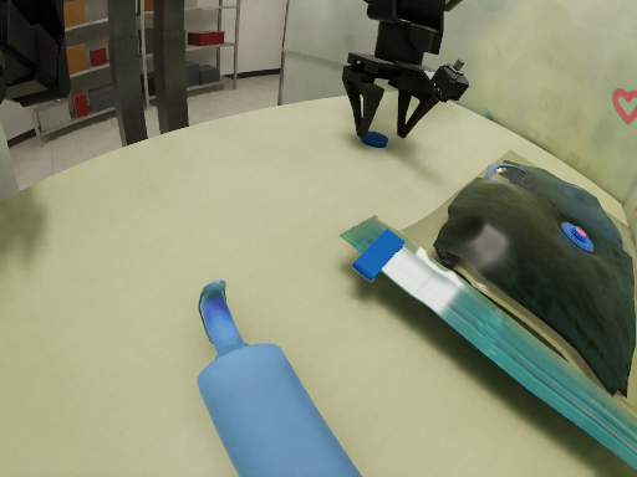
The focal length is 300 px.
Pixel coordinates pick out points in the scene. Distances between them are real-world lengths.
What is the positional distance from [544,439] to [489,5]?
79.4cm

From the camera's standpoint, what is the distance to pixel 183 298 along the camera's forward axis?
0.172m

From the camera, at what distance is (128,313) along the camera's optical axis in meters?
0.156

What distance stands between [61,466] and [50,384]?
0.159ft

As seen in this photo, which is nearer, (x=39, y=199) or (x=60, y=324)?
(x=60, y=324)

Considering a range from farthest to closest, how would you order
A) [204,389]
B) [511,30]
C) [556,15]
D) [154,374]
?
[511,30]
[556,15]
[154,374]
[204,389]

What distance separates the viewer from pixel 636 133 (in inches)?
13.91

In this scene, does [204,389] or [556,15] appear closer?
[204,389]

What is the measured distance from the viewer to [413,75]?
11.45 inches

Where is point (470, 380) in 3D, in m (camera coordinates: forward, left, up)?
(0.152, -0.091, -0.085)

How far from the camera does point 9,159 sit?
18.99 inches

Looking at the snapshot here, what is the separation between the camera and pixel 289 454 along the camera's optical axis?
0.080m

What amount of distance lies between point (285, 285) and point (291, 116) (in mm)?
310

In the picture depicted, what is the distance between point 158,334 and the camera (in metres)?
0.151

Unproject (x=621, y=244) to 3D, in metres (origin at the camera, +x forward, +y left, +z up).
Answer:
(0.272, -0.419, -0.008)

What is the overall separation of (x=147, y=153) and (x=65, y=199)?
10.9 centimetres

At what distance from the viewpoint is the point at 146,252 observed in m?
0.194
